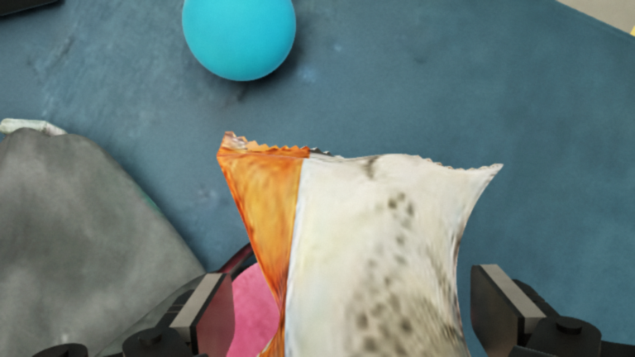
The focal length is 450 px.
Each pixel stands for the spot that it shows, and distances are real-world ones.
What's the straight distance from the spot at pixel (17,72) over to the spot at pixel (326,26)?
Close to 19.8 cm.
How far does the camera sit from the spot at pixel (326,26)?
Roughly 28.6 cm from the viewpoint.
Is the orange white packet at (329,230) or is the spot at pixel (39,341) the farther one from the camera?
The spot at pixel (39,341), by depth.
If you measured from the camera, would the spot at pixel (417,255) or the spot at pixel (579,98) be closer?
the spot at pixel (417,255)
